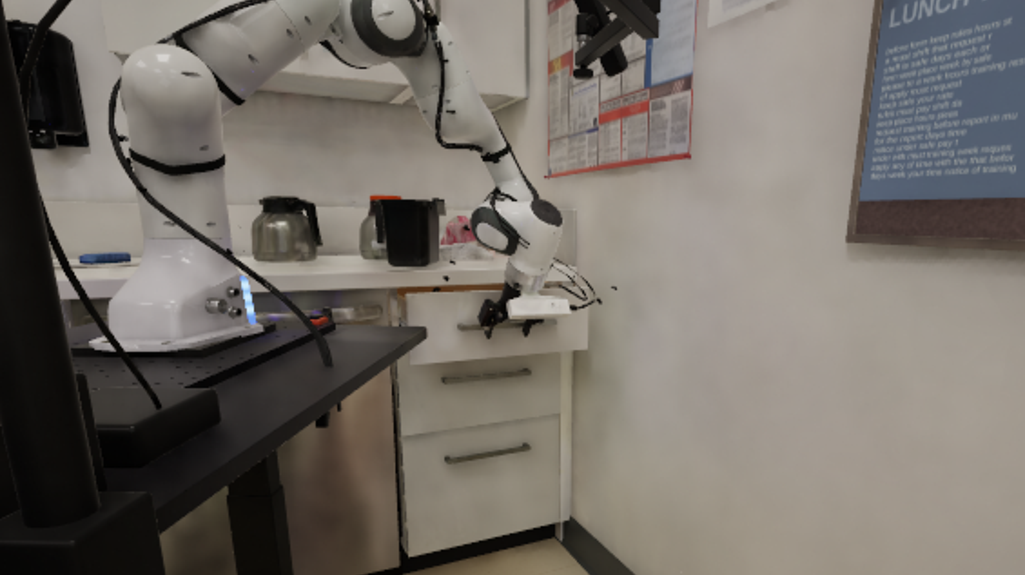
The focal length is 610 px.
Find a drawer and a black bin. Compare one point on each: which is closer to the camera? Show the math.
Drawer: at (485, 483), depth: about 169.7 cm
Black bin: at (419, 247), depth: about 151.9 cm
Depths: 151.9 < 169.7
Closer: black bin
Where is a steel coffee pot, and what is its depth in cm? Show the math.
Location: (285, 224)
Edges: (250, 231), (318, 231)
Apparent size = 318 - 250 = 68 px
True size: about 17.8 cm
Distance from the camera = focal length * true size / apparent size = 610 * 17.8 / 68 = 159.7 cm
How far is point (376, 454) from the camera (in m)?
1.534
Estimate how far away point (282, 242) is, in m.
1.602
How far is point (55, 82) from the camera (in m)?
1.495
